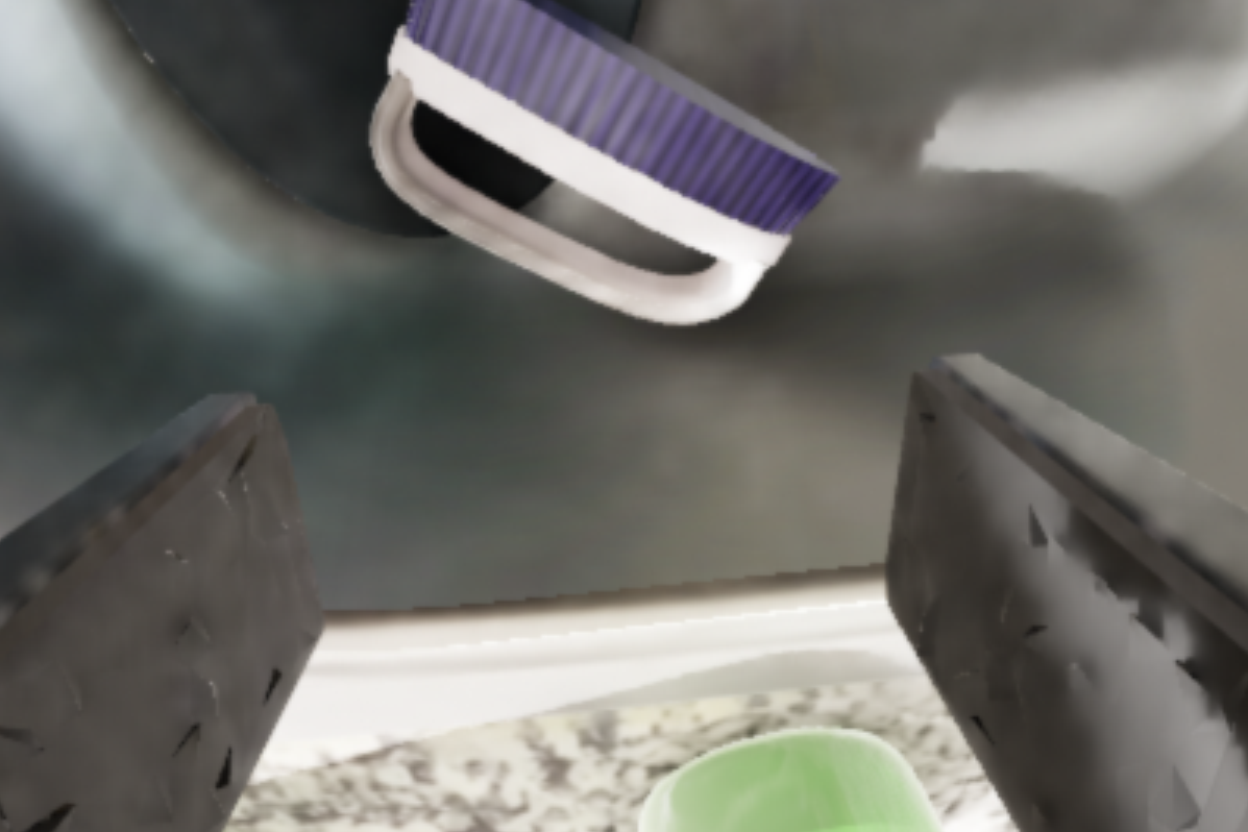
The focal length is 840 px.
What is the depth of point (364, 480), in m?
0.227
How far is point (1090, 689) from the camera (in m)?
0.047
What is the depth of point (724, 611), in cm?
20.0
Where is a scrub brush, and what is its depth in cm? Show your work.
Position in the image: (486, 45)
Edge pixels: (391, 54), (771, 265)
Size in pixels = √((771 − 391)² + (265 − 54)²) = 435 px
True size ≈ 11.8 cm
Depth = focal length × true size / size in pixels = 840 × 11.8 / 435 = 22.8 cm
